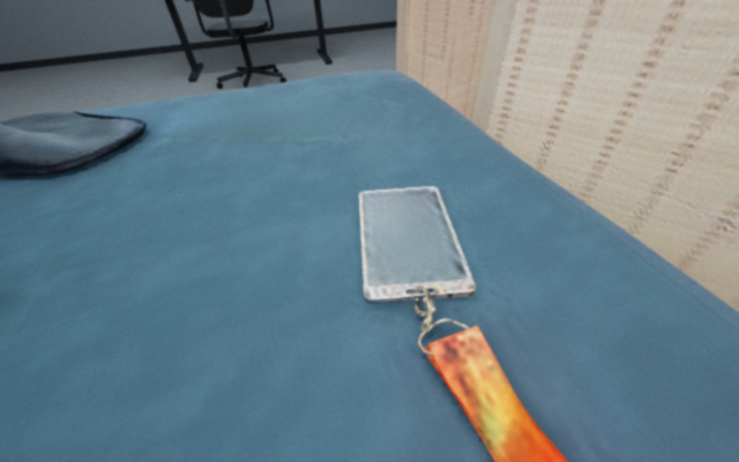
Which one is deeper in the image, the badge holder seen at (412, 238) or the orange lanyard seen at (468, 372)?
badge holder
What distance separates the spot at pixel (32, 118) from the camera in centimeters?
34.2
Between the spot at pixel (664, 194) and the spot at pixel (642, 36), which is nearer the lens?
spot at pixel (642, 36)
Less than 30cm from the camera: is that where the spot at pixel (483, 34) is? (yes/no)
no
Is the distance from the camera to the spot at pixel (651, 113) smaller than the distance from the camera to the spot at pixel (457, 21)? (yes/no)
yes
